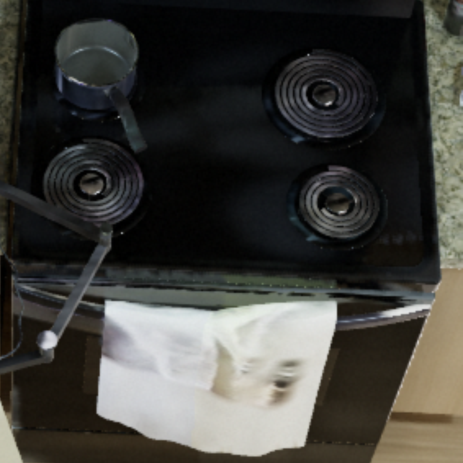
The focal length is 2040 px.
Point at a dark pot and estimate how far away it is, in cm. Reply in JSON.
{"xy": [98, 77], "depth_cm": 375.5}
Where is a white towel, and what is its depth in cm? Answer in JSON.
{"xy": [242, 408], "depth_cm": 378.5}
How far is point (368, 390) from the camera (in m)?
3.918
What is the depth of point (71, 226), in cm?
340.1
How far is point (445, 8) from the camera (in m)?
3.947
